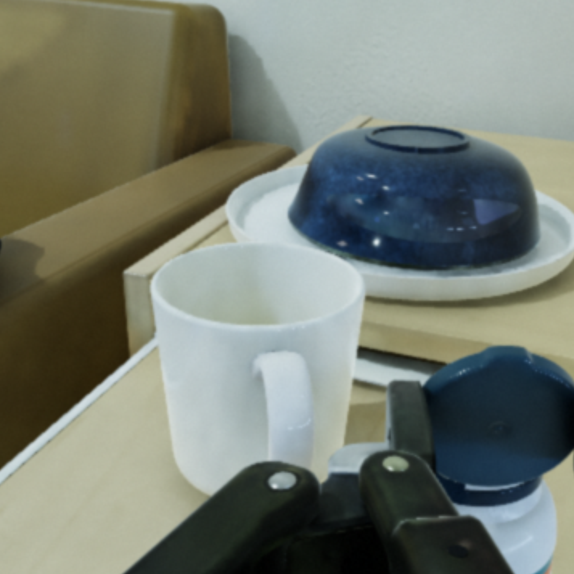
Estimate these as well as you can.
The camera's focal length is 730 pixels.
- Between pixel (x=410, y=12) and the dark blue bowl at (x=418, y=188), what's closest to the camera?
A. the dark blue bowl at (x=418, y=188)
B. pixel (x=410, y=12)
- A
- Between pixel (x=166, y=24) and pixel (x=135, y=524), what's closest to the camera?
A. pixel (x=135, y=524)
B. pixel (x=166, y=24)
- A
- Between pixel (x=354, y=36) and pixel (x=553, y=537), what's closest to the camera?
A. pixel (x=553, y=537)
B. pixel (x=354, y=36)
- A
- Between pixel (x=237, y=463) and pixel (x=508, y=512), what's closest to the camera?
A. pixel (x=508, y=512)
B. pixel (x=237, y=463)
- A
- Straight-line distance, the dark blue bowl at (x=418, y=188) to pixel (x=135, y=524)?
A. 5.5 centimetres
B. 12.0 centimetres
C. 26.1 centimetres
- C
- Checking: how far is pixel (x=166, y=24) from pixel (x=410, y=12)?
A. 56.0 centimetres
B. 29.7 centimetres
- B
